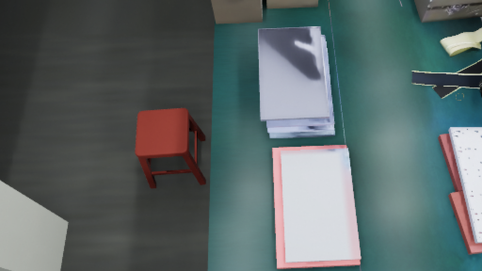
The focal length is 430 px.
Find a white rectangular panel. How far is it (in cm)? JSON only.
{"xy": [313, 216], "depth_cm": 196.4}
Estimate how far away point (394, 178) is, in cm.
208.3
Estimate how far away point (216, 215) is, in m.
2.01
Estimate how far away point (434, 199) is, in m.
2.04
